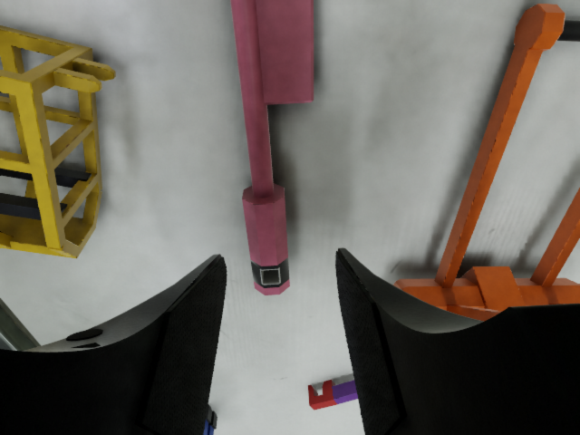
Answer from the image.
Input: Tell me how far into the scene the brake shaft near [284, 78] sits, measured from the camera.
Output: 134 mm
Input: what is distance of the spot at pixel [228, 362] to the camera
Output: 276 mm
Input: Checking: how far is the stay near [344, 394] from my camera right now?
Output: 283 mm
Input: Please report the distance between the lens and the cage near [29, 233].
Output: 154 mm
Input: How far would I have to move to get from the stay near [344, 394] to the cage near [29, 233] in a straight line?
Output: 246 mm
